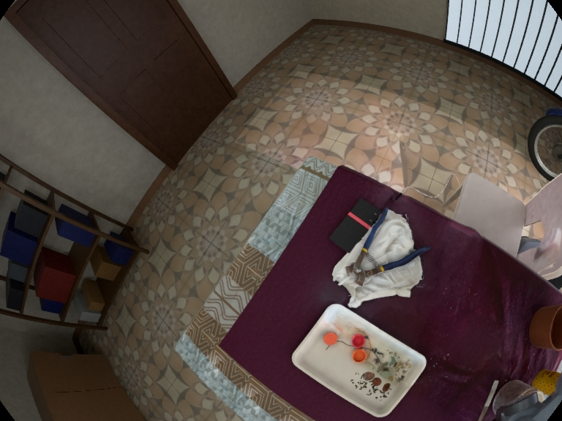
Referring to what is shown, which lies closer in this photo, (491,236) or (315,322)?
(315,322)

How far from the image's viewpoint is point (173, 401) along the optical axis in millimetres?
1247

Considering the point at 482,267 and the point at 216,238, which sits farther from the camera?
the point at 216,238

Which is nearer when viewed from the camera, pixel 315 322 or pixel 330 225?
pixel 315 322

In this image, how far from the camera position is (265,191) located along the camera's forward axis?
1701 millimetres

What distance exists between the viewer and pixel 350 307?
50.3cm

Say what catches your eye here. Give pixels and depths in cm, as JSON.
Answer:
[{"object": "white tray", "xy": [328, 369], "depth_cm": 46.1}, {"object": "blue handled nippers", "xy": [376, 270], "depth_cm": 50.4}]

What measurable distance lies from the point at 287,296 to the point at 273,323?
0.08 m

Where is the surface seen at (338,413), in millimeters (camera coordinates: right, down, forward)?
(140, 496, 407)

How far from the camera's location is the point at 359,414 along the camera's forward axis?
0.39 metres

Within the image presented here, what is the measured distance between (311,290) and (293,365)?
0.658 ft

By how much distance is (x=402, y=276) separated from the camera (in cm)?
49.3

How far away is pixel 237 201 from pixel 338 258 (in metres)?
1.28

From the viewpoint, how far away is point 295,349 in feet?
1.67

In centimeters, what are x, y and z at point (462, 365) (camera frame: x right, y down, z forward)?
(44.0, 37.6, 35.3)

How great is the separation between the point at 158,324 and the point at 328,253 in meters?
1.67

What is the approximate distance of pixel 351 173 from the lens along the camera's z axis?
648 mm

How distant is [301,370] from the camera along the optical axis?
19.01 inches
